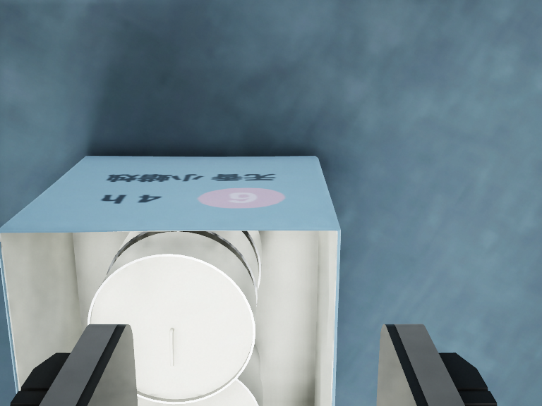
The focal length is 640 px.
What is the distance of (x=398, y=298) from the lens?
21.8 centimetres

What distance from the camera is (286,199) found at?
0.156 metres

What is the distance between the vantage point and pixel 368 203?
0.684ft

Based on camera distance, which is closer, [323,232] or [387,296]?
[323,232]

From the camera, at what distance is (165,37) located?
0.193 m

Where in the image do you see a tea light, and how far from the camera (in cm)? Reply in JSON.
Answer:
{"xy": [213, 295], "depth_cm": 14.5}

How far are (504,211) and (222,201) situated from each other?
103 millimetres

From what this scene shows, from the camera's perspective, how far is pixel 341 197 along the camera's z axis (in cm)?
20.8

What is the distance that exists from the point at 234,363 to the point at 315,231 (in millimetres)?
52

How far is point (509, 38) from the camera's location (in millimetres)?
193

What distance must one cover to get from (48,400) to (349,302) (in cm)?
14.2

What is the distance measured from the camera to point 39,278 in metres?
0.160

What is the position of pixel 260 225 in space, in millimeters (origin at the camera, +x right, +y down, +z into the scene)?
(-2, 5, 137)

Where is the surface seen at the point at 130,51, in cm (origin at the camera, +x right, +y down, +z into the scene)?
(-4.2, -4.6, 19.4)

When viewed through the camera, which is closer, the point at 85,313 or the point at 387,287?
the point at 85,313

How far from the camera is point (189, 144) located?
20.3 cm

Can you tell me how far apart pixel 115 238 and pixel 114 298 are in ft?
0.149

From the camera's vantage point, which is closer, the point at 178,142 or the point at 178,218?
the point at 178,218
